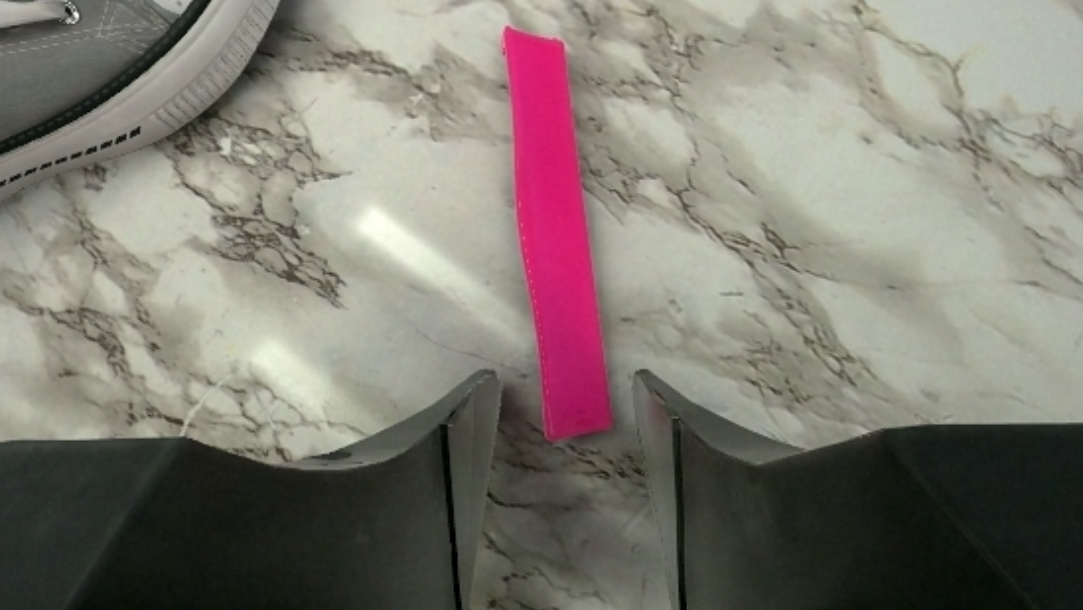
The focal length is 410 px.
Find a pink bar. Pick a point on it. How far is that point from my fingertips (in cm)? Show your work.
Where the fingertips would meet: pixel (560, 371), depth ≈ 14.0 cm
Pink bar: pixel (535, 156), depth ≈ 15.7 cm
Forward = object depth - fingertip depth = 15.7 - 14.0 = 1.7 cm
Right of the fingertips ≈ -1.0 cm
Down from the fingertips ≈ -8.0 cm
Distance = √(forward² + right² + down²) = √(1.7² + (-1.0)² + (-8.0)²) = 8.2 cm
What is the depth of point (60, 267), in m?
0.17
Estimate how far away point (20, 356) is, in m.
0.17
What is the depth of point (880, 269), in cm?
16.4
